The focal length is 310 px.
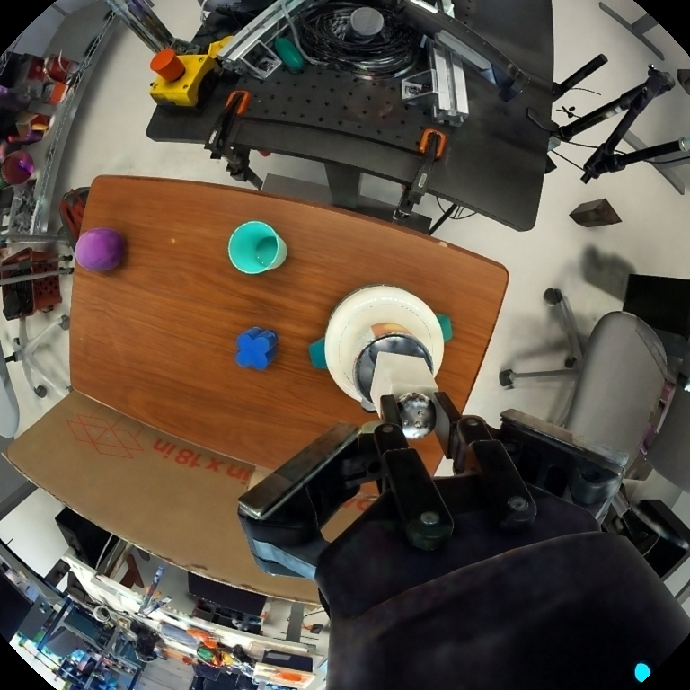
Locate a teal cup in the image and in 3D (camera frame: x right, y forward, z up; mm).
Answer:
[254, 255], at (-101, 326, 100)

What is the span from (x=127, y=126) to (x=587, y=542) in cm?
168.5

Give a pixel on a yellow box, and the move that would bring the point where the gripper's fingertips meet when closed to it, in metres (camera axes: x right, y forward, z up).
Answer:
(182, 82), offset (-0.254, 0.098, 0.386)

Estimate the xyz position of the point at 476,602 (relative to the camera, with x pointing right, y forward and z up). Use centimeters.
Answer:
(1.8, 3.0, -3.6)

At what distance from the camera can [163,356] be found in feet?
1.178

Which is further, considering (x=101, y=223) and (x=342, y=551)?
(x=101, y=223)

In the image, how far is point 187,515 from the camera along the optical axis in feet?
1.006

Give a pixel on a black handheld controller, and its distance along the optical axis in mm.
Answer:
[484,57], 235 mm

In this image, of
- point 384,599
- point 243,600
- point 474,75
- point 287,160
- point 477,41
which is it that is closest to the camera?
point 384,599

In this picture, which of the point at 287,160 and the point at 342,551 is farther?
the point at 287,160

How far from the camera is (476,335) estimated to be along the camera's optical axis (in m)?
0.349

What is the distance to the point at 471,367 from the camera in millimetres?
357

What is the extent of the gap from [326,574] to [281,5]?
1.849 feet

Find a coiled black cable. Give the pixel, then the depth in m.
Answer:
(398, 58), 0.275 m

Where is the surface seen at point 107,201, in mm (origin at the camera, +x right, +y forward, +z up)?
(-332, 311, 200)

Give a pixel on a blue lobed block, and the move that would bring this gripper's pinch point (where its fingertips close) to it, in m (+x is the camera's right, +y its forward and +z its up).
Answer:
[257,340], offset (-0.129, 0.143, 0.041)

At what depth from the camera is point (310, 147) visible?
34.3 centimetres

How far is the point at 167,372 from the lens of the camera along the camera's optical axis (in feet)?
1.194

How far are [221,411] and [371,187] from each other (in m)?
0.927

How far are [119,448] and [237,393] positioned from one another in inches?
8.59

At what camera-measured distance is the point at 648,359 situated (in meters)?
0.622

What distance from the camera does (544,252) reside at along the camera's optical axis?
1.038 metres
